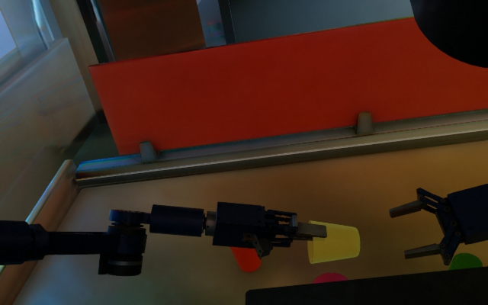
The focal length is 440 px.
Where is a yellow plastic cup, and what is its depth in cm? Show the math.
Pixel: (321, 250)
Edges: (333, 224), (333, 260)
Size in pixels = 260 − 224 = 36 px
Real size ≈ 6.4 cm
Depth = focal length × real size ÷ size in pixels = 440 × 6.4 ÷ 36 = 78.2 cm
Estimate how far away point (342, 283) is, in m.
0.211
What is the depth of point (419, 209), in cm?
78.9
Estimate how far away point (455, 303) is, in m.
0.192
